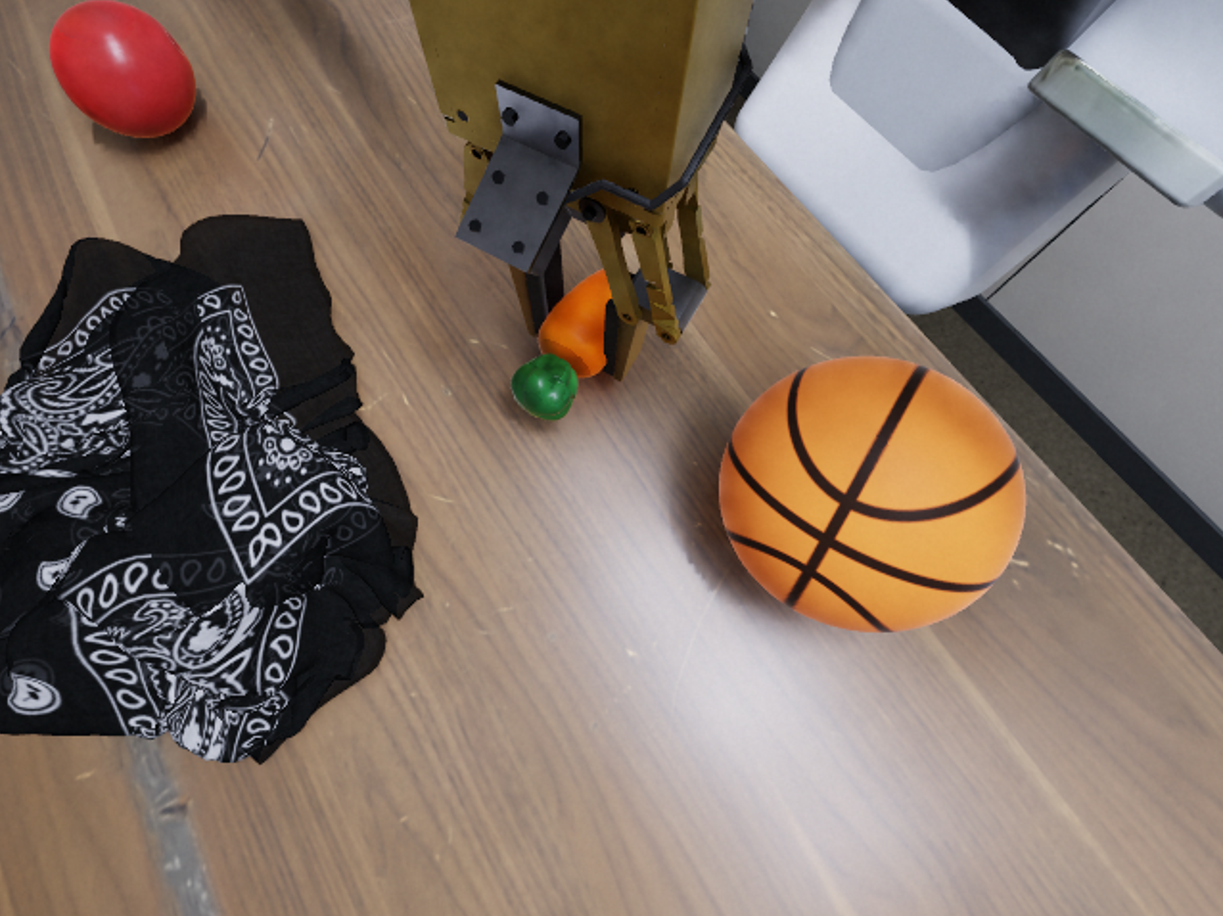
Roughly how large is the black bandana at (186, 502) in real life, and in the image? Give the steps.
Physical size ≈ 24.2 cm
Opposite edges: (6, 383), (384, 633)
Size in pixels = sqrt((384 - 6)^2 + (633 - 383)^2) = 453 px
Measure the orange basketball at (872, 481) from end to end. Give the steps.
Physical size ≈ 10.6 cm
Opposite edges: (872, 356), (872, 632)
Size in pixels = 632 - 356 = 276 px
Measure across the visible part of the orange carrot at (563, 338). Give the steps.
Physical size ≈ 3.8 cm
Opposite edges: (542, 323), (601, 367)
Size in pixels = sqrt((601 - 542)^2 + (367 - 323)^2) = 74 px
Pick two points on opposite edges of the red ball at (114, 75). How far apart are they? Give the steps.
Physical size ≈ 7.4 cm
Opposite edges: (80, 110), (163, 27)
Size in pixels = sqrt((163 - 80)^2 + (110 - 27)^2) = 117 px
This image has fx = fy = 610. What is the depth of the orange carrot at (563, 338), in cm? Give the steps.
Distance from the camera = focal length * physical size / size in pixels = 610 * 3.8 / 74 = 31.3 cm
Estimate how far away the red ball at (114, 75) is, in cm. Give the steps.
Distance from the camera = focal length * physical size / size in pixels = 610 * 7.4 / 117 = 38.6 cm
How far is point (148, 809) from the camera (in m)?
0.287
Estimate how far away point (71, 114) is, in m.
0.444
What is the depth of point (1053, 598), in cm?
30.0
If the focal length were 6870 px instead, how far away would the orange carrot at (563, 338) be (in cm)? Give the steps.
Distance from the camera = focal length * physical size / size in pixels = 6870 * 3.8 / 74 = 352.8 cm
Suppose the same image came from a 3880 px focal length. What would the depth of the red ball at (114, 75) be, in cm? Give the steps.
Distance from the camera = focal length * physical size / size in pixels = 3880 * 7.4 / 117 = 245.4 cm
